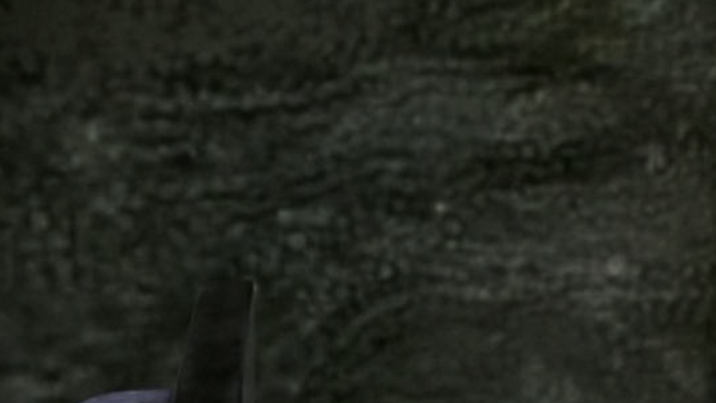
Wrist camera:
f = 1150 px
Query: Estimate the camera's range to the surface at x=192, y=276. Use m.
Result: 0.234
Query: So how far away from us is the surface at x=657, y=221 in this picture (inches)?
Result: 9.5
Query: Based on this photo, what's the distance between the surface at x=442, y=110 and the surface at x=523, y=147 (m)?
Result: 0.019
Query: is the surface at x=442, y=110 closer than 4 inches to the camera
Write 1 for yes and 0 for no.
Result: 0
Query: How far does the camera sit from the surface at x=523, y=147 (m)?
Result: 0.237
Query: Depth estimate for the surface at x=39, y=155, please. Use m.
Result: 0.227
